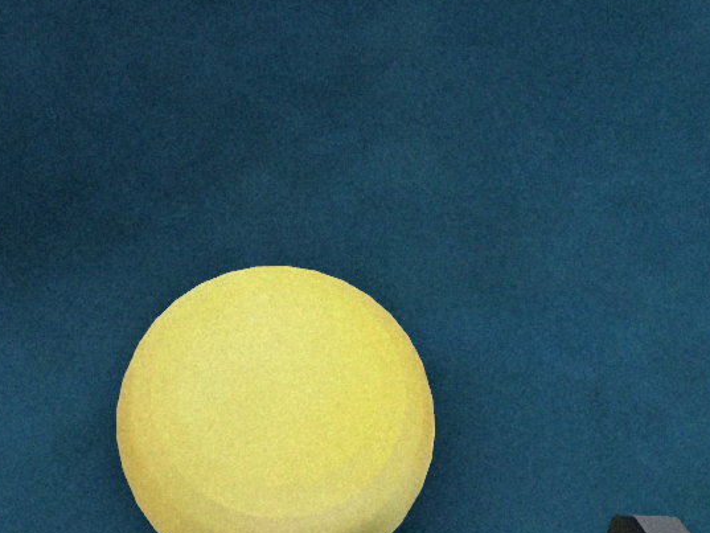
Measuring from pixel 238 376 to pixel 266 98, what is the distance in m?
0.090

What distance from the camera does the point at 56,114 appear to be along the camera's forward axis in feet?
0.819

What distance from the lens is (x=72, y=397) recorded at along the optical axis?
22.7 cm

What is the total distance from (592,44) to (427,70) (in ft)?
0.115

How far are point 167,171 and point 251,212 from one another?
0.062ft

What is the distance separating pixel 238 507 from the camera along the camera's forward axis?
7.07 inches

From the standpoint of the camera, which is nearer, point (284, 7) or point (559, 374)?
point (559, 374)

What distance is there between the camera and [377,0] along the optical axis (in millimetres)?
267

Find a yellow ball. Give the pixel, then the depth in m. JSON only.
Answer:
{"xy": [308, 372], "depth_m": 0.181}

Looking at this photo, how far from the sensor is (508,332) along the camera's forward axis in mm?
240

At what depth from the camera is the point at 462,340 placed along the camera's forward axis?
238mm

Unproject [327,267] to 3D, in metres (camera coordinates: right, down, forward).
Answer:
(-0.005, 0.000, 0.242)

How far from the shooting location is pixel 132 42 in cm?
25.8

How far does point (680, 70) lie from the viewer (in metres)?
0.266

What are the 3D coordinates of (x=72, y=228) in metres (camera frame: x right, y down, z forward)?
(-0.055, -0.008, 0.240)

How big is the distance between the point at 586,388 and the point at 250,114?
0.279ft
